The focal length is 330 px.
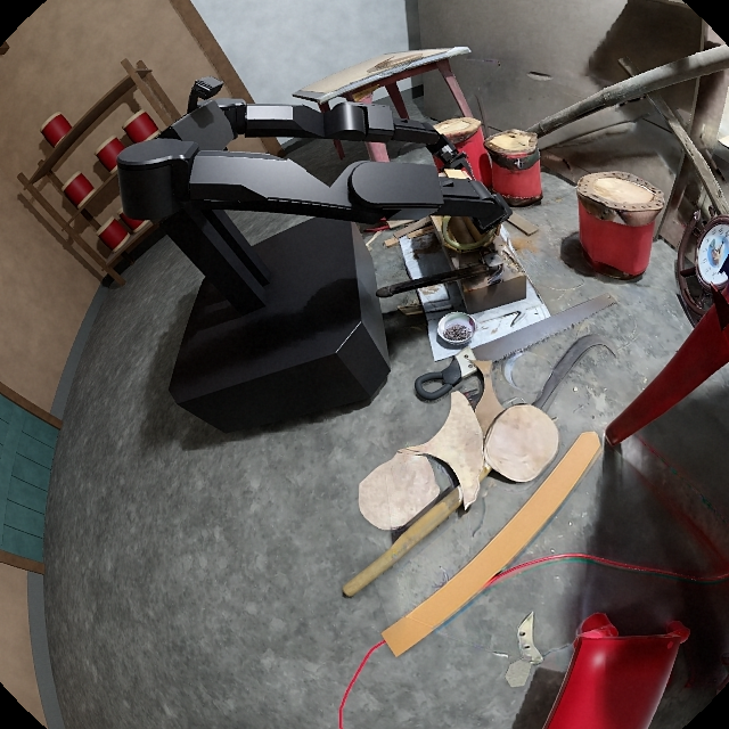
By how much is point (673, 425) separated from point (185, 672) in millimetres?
1478

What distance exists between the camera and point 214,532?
82.5cm

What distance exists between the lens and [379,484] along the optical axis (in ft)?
2.43

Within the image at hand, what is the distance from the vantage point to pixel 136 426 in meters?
1.24

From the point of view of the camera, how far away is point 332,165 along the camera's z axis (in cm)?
189.7

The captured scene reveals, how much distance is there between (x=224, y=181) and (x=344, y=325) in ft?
1.26

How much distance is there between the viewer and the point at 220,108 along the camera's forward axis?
22.44 inches

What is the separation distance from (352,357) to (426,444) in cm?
26.6

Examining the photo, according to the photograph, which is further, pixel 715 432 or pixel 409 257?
pixel 409 257

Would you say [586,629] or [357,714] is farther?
[357,714]

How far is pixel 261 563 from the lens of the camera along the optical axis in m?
0.73

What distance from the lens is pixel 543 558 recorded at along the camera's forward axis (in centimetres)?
52.0

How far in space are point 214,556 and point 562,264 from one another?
4.430 ft

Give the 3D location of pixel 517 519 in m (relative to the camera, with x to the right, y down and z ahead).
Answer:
(0.314, 0.319, 0.582)

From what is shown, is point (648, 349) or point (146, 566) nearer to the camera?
point (648, 349)

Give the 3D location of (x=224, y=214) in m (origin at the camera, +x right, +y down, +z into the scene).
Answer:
(-0.361, -0.388, 0.752)

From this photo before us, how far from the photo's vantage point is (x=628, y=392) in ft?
2.02

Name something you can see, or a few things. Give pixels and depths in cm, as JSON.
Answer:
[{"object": "red drum", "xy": [623, 228], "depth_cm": 61.7}, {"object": "hand saw", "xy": [543, 328], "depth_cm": 78.3}, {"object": "long orange plank", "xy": [467, 586], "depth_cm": 54.7}, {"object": "round beige disc", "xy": [530, 432], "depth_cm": 65.1}, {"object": "red footstool", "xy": [604, 655], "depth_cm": 27.1}]
